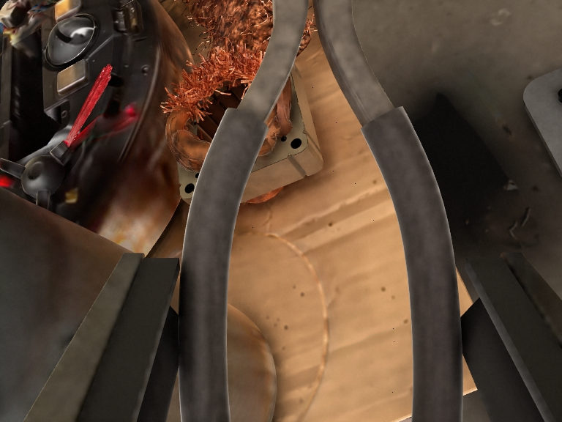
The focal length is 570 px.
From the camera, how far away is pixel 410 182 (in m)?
0.122

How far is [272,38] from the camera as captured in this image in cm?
12.4

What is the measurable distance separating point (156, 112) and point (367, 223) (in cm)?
13.6

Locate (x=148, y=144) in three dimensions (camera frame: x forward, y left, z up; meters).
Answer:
(0.320, 0.074, 0.037)

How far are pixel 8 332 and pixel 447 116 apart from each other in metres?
0.743

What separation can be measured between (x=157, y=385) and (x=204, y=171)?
4.4 cm

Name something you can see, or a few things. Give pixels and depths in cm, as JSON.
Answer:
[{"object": "dark grey pliers", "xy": [432, 234], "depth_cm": 12.1}]

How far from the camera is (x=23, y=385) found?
0.516 ft

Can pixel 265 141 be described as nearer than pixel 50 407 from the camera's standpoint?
No

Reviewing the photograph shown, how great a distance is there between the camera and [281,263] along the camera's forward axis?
1.010 feet

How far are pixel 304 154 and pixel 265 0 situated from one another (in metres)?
0.143

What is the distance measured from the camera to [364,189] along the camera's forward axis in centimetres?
30.5

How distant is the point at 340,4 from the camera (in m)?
0.126

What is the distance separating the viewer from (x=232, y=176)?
12.0 centimetres

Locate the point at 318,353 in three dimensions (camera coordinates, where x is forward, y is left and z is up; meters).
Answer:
(0.278, -0.018, -0.069)

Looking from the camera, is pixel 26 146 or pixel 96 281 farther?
pixel 26 146

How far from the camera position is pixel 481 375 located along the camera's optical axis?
11.3cm

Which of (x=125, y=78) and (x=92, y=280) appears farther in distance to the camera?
(x=125, y=78)
